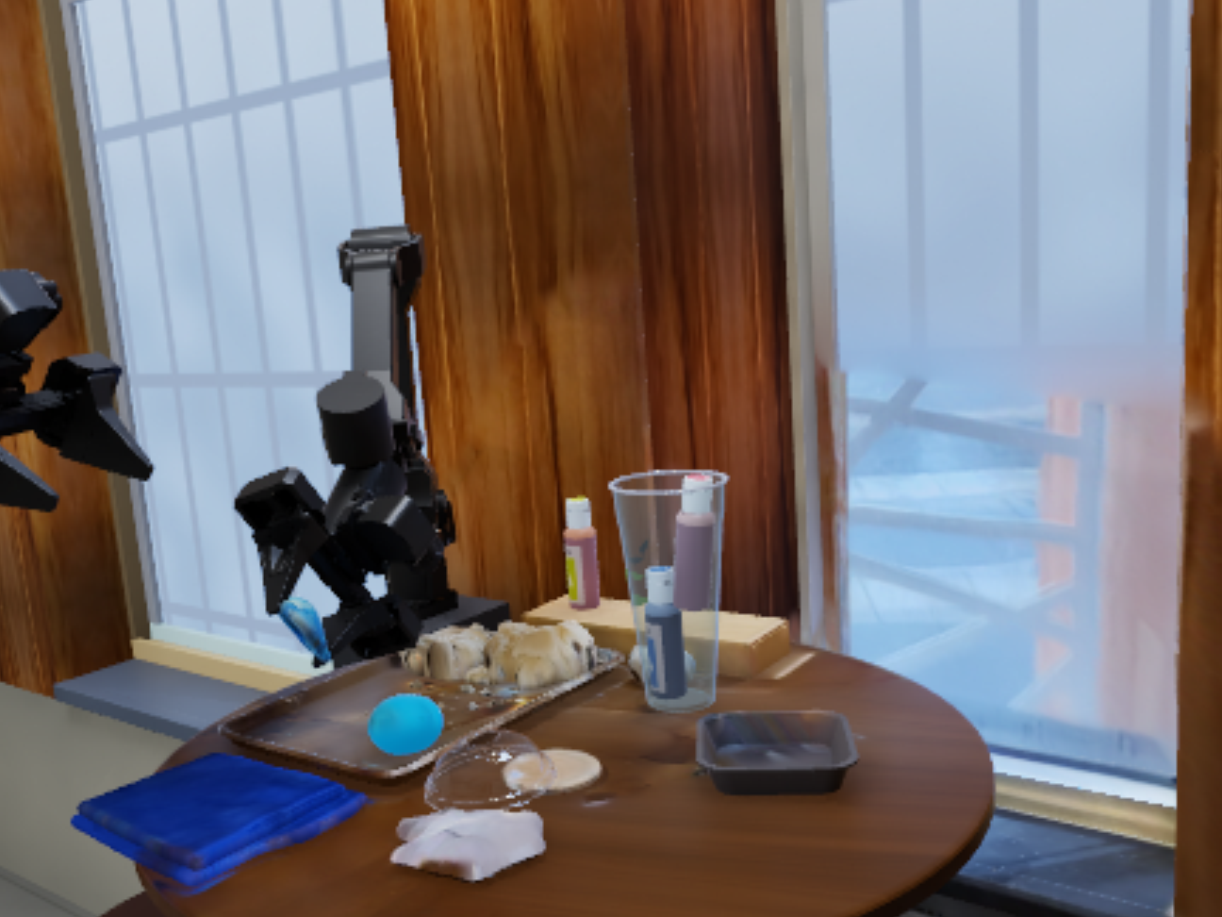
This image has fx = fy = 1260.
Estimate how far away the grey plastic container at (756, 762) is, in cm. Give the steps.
Actual size ~ 10.4 cm
Opposite edges: (696, 752), (856, 752)
Size in pixels = 856 - 696 = 160 px
Distance = focal length * actual size / size in pixels = 1260 * 10.4 / 160 = 81.9 cm
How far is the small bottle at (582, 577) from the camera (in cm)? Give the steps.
Actual size ~ 7.8 cm
Opposite edges: (579, 529), (585, 610)
Size in pixels = sqrt((585 - 579)**2 + (610 - 529)**2) = 81 px
Distance = focal length * actual size / size in pixels = 1260 * 7.8 / 81 = 121.3 cm
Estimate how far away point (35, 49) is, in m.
2.127
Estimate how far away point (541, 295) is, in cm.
134.5
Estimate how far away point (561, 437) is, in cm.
136.6
